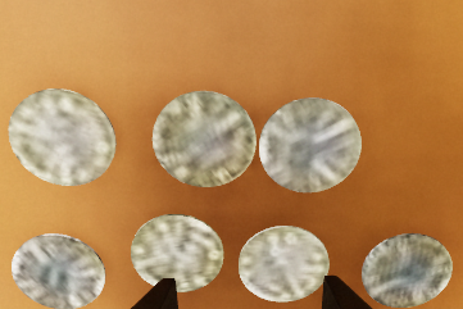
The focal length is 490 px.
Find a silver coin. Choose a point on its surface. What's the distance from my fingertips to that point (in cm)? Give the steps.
Where the fingertips would meet: at (250, 298), depth ≈ 11.3 cm
Silver coin: at (331, 141), depth ≈ 12.0 cm
Forward = object depth - fingertip depth = 12.0 - 11.3 = 0.7 cm
Right of the fingertips ≈ 2.0 cm
Down from the fingertips ≈ -3.6 cm
Total distance = sqrt(forward^2 + right^2 + down^2) = sqrt(0.7^2 + 2.0^2 + (-3.6)^2) = 4.2 cm
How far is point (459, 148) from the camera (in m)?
0.123
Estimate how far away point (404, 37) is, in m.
0.111
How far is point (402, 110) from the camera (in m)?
0.119
